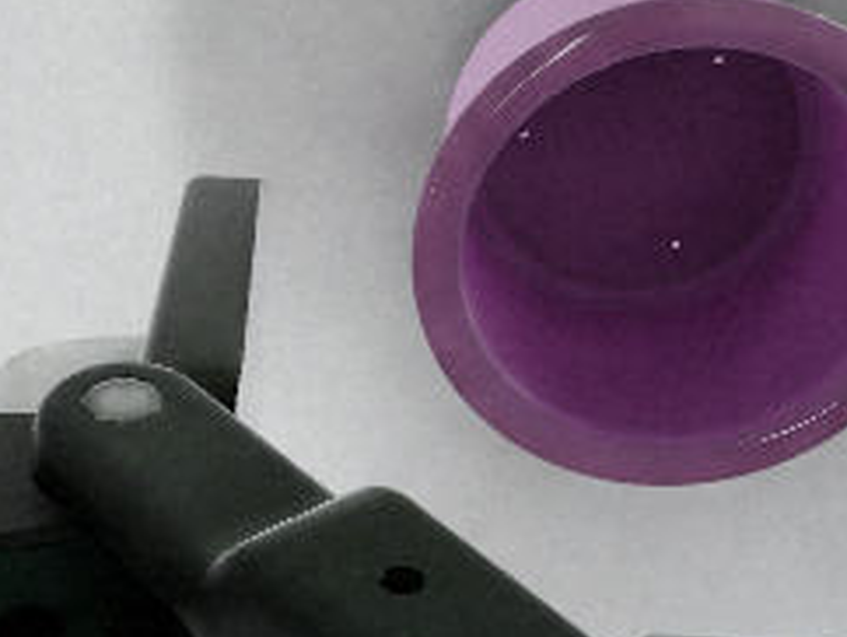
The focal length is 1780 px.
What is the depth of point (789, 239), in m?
0.225
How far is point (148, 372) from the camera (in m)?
0.119
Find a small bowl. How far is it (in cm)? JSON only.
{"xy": [796, 236], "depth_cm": 22.4}
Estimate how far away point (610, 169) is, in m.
0.224
